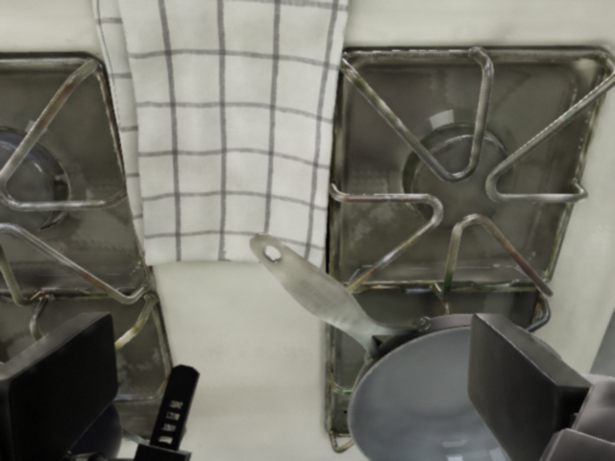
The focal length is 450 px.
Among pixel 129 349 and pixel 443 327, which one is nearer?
pixel 443 327

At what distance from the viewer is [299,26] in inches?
12.26

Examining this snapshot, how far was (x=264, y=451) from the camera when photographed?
561mm

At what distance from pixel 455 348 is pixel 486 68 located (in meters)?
0.26

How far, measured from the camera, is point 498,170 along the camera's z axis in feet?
1.15

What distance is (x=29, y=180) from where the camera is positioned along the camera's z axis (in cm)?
37.4

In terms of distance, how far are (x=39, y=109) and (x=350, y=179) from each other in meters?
0.27

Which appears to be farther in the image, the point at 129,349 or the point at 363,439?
the point at 129,349

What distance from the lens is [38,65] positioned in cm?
34.2

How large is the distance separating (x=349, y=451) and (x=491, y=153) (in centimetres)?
40.7

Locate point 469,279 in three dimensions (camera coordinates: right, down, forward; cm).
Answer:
(16.2, 4.8, 44.6)

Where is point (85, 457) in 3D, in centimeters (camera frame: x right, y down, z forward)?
(-5.2, 5.3, 10.4)

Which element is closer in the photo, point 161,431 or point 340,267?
point 161,431

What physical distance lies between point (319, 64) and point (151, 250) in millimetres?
211

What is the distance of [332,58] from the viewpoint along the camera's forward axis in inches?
12.66

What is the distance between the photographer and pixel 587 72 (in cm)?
36.1

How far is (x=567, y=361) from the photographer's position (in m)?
0.48
